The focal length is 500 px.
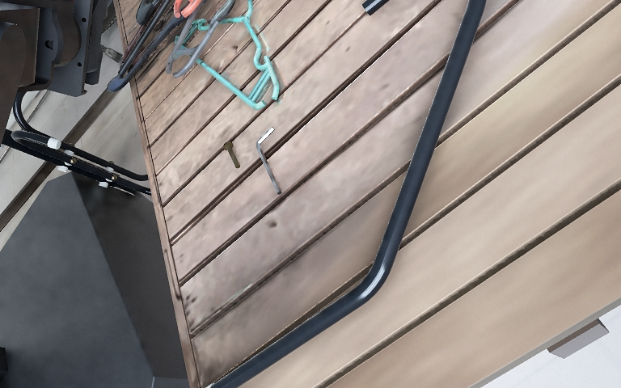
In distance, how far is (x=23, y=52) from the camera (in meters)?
0.341

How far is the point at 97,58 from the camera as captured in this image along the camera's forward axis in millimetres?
480

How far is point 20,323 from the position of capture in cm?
81.2

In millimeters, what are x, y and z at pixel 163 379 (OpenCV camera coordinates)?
(-170, 215, 578)

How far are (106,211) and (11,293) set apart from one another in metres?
0.228

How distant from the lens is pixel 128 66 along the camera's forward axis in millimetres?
676

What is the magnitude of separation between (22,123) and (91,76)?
39.7 centimetres

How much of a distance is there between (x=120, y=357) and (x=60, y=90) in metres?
0.337

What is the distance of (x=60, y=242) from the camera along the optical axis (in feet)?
2.705

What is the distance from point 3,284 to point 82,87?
617 millimetres

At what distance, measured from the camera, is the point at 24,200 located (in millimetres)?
1462

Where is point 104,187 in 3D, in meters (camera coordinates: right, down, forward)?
(-0.380, -0.013, 0.918)

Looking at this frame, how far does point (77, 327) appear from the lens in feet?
2.306

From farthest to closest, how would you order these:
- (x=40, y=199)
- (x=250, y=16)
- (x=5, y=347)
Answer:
(x=40, y=199) → (x=5, y=347) → (x=250, y=16)

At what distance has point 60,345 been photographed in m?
0.714

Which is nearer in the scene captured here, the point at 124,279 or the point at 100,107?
the point at 124,279

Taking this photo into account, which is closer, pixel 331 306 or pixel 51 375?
pixel 331 306
